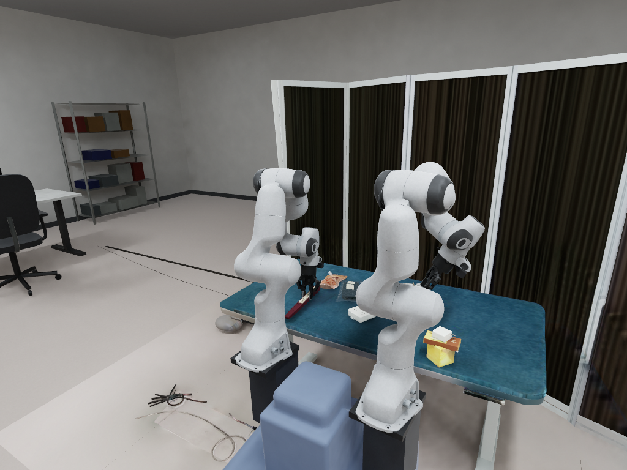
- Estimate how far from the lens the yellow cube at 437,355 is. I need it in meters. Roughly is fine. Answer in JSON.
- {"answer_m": 1.4}
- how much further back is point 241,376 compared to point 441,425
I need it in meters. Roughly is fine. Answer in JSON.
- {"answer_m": 0.4}
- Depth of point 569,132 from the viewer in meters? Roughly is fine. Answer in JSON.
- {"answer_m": 1.7}
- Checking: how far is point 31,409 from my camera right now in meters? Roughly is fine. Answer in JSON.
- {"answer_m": 2.1}
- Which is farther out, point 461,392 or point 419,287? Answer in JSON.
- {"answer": "point 461,392"}
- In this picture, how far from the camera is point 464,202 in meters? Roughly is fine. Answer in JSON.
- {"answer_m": 2.2}
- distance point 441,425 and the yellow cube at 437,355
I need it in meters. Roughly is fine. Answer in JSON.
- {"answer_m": 0.8}
